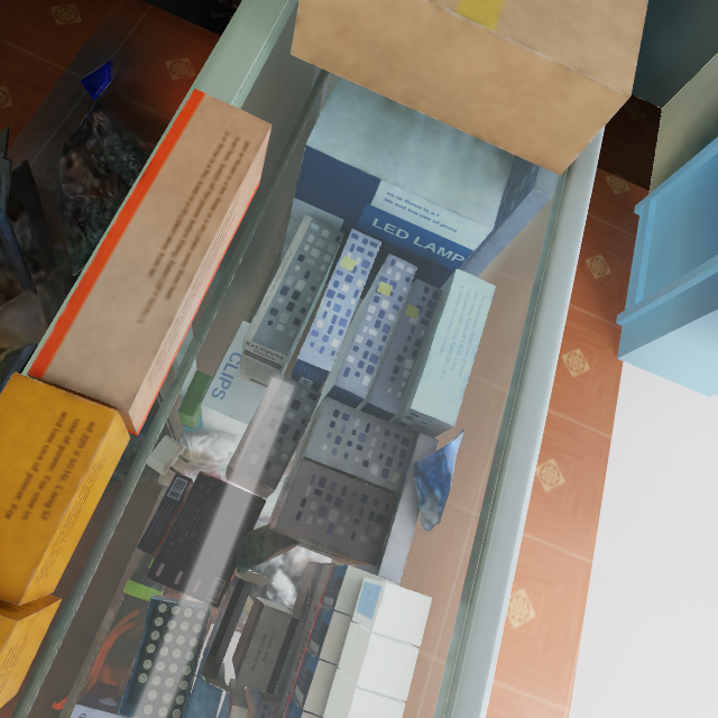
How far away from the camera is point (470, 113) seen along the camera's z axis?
0.547 m

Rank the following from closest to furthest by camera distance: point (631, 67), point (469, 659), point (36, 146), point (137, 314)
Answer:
1. point (137, 314)
2. point (469, 659)
3. point (631, 67)
4. point (36, 146)

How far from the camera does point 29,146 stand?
1.722 metres

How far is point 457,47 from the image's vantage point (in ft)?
1.605

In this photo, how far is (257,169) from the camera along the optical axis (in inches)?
17.68

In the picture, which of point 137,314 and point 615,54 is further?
point 615,54

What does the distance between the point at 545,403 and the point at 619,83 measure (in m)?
0.275

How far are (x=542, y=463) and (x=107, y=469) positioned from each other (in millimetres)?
1603

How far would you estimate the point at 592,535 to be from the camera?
5.709 ft

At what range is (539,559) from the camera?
66.08 inches

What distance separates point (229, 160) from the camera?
1.333 feet

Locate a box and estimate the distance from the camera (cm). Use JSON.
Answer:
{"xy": [122, 291], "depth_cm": 35.8}

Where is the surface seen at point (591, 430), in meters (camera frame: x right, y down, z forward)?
(0.749, 0.229, 1.854)

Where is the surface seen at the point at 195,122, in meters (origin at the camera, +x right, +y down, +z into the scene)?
(-0.116, -0.167, 0.408)

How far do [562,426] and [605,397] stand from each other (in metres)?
0.201

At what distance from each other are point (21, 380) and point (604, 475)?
1810mm

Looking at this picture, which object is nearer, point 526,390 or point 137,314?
point 137,314

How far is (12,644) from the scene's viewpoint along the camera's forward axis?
0.278 meters
